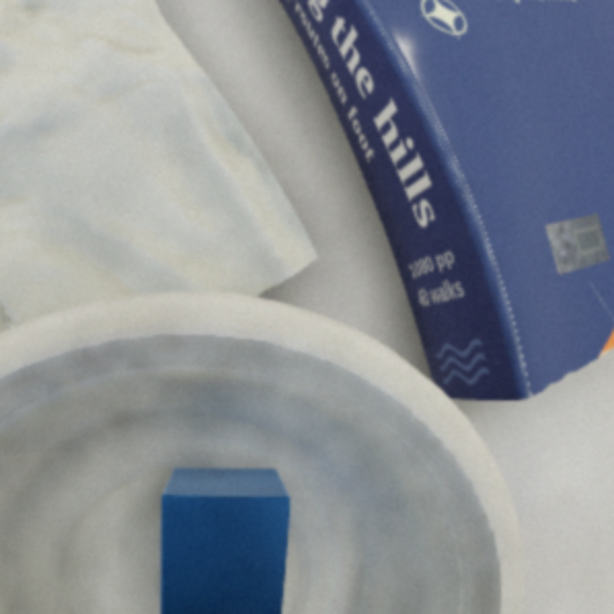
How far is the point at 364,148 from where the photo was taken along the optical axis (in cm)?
14.5

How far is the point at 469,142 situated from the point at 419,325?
2.34 inches

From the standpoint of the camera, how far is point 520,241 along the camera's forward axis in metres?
0.116

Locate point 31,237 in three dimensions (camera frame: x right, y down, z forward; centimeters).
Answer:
(-7.8, -2.1, 12.2)

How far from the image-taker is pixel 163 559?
95mm

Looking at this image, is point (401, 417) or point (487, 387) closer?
point (401, 417)

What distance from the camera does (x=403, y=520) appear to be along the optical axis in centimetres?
11.5

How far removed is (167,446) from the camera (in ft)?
0.407

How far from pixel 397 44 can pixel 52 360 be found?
112mm

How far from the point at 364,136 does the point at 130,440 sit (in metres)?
0.112

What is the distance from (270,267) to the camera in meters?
0.124

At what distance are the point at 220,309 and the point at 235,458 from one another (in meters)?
0.065

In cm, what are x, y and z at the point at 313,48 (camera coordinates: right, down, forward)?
(0.7, -8.7, 14.9)

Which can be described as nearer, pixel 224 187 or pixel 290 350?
pixel 290 350

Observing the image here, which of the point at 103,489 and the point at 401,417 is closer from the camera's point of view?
the point at 401,417

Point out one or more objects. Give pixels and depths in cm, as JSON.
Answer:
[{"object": "blue book", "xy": [489, 97], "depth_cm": 12.0}, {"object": "white napkin", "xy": [130, 138], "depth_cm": 12.2}]

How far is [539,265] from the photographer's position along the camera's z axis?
11.7 centimetres

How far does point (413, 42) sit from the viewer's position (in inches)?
4.56
